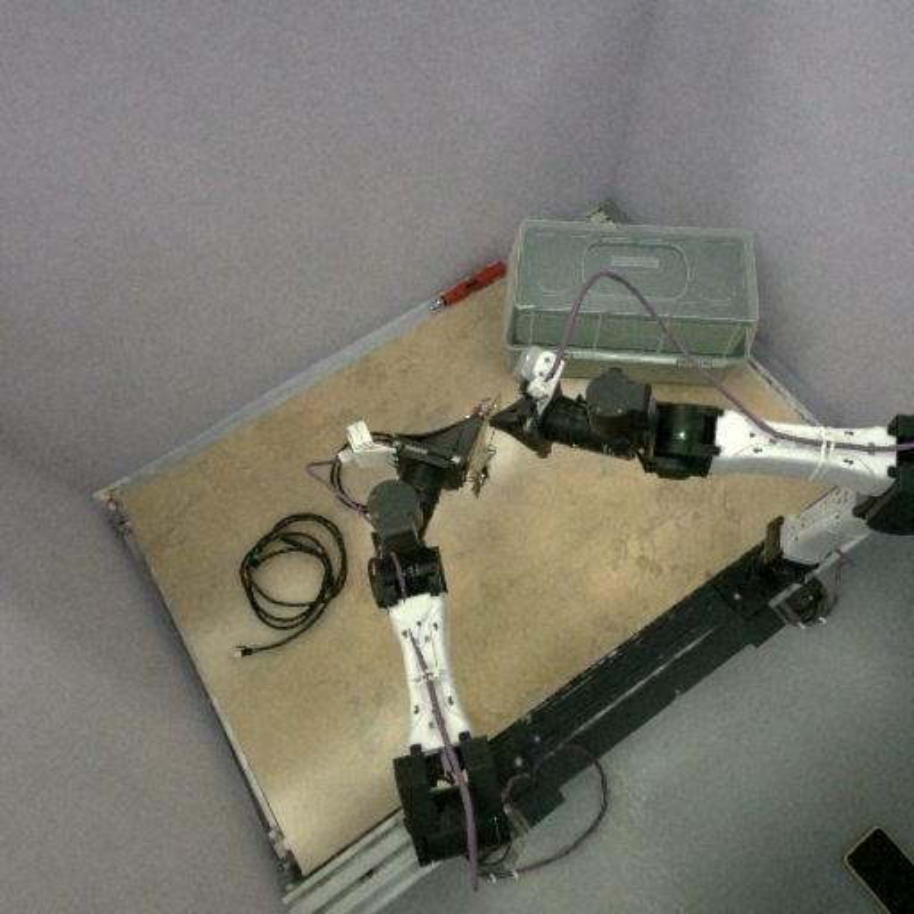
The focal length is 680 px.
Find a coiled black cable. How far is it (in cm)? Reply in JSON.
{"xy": [313, 518], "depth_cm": 119.1}
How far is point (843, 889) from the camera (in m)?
0.952
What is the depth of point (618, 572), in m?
1.145
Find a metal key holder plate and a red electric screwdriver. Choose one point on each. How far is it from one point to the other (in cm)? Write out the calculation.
Metal key holder plate: at (477, 477), depth: about 102.4 cm
Red electric screwdriver: at (454, 297), depth: about 136.6 cm
Difference in the image plane: about 35.2 cm
Depth difference = 136.6 - 102.4 = 34.2 cm
Straight-line distance = sqrt(difference in the image plane^2 + depth difference^2) = sqrt(35.2^2 + 34.2^2) = 49.1 cm
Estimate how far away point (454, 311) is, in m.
1.362
